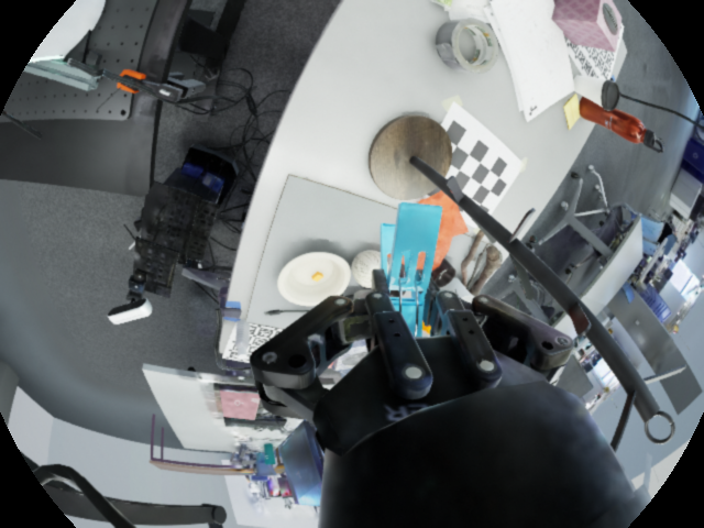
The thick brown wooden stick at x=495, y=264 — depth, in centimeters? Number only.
67.8

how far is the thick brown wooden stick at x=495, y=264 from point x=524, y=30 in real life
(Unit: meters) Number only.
0.611

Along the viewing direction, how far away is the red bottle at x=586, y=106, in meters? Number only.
0.404

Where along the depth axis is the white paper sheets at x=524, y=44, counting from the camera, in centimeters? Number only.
31.5

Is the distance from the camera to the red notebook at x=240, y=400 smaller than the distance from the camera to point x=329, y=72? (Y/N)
N

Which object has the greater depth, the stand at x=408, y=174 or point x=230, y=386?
point x=230, y=386

